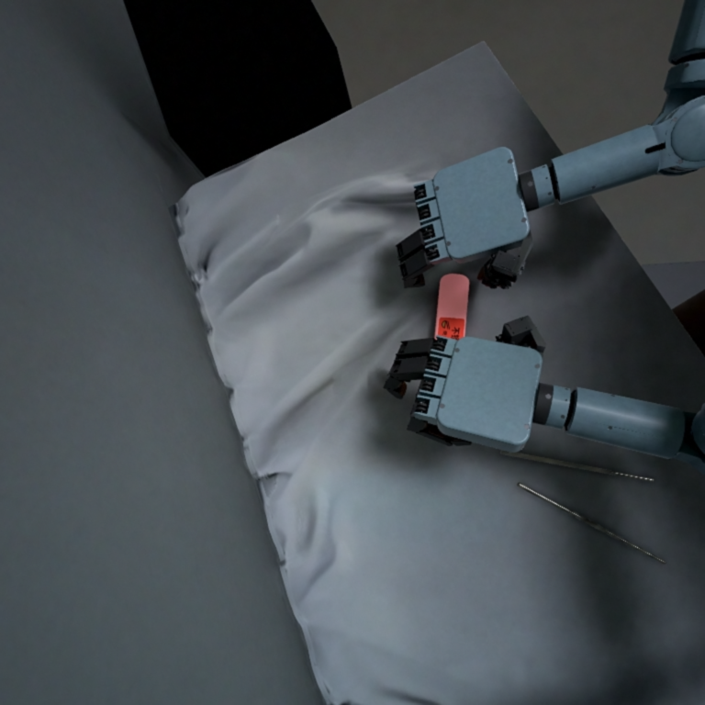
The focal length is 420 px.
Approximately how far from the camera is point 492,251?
472 mm

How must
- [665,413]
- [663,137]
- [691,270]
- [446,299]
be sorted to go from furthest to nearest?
[691,270], [446,299], [663,137], [665,413]

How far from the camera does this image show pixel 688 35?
1.302 ft

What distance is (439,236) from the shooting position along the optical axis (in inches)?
19.24

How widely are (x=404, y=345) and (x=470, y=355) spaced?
0.097m

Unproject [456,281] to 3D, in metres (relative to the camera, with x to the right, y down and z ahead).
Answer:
(0.149, -0.102, 0.598)

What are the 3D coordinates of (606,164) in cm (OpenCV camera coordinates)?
(24.9, -18.4, 41.0)

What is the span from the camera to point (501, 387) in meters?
0.426

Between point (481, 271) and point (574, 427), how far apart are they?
9.91 inches

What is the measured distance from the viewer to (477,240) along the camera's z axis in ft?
1.538

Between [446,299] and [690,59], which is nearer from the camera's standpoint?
[690,59]

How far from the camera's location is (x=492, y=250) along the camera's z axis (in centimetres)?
46.8

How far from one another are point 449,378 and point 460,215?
188mm

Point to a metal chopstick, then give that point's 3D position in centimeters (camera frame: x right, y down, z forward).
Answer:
(654, 557), at (35.7, 24.2, 49.4)

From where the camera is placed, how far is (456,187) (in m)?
0.479

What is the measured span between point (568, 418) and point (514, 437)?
5.6 centimetres

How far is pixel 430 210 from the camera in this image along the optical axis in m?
0.493

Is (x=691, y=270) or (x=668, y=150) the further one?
(x=691, y=270)
